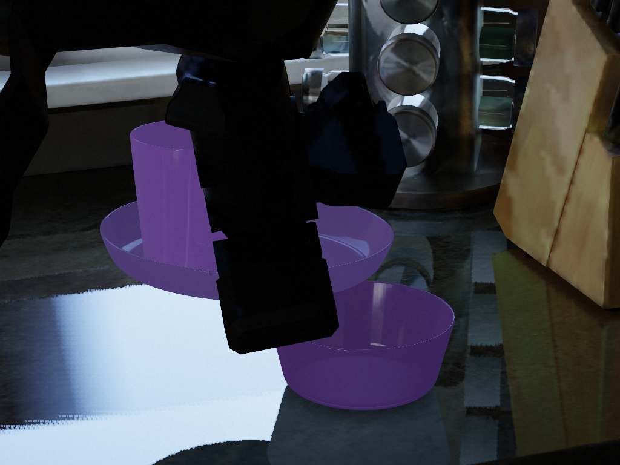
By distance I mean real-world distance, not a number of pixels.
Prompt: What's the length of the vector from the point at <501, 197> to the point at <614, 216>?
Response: 0.17 m

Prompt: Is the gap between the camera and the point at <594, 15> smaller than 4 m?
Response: yes

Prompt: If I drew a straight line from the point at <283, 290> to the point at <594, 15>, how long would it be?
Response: 0.43 m

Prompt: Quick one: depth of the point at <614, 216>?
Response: 1.57 m

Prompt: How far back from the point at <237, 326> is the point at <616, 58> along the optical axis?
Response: 0.31 m

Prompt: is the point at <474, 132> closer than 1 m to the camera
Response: no

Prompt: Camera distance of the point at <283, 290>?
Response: 1.24 m

